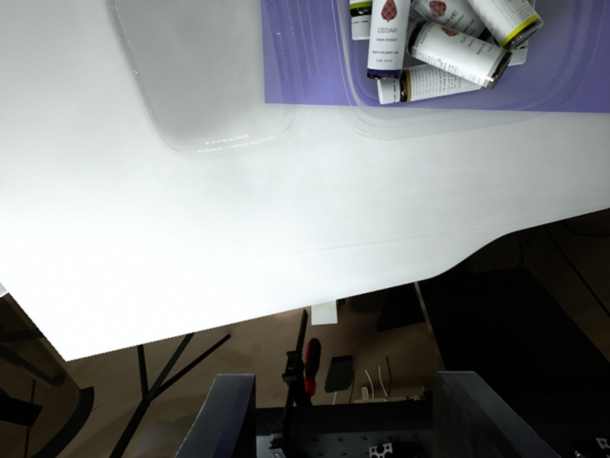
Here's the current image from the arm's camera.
How far away does pixel [483, 308] sit from the point where this was shot?
A) 144 centimetres
B) 72 centimetres
C) 575 centimetres
D) 288 centimetres
B)
Given the white bottle at [396, 19] and the black stand at [118, 449], return the one farther from the camera.
A) the black stand
B) the white bottle
A)
Estimate the distance from the camera to pixel [229, 389].
A) 6 centimetres
B) 52 centimetres
C) 13 centimetres
D) 26 centimetres
A)
Guess how far pixel [473, 347] is from the lens.
A) 58 centimetres
B) 12 centimetres
C) 27 centimetres
A)
Check: pixel [451, 355] nearer than 37 centimetres to camera?
A) No
B) Yes
A)
How far back from the lens is pixel [3, 290]?
A) 24 centimetres
B) 12 centimetres
C) 51 centimetres
C)
Please tell me the depth of pixel [558, 351] as seen from the camera.
A) 59 centimetres
B) 123 centimetres
A)
How far into the scene is pixel [15, 416], counting from the camera?
A) 35 centimetres
B) 60 centimetres
C) 104 centimetres
C)
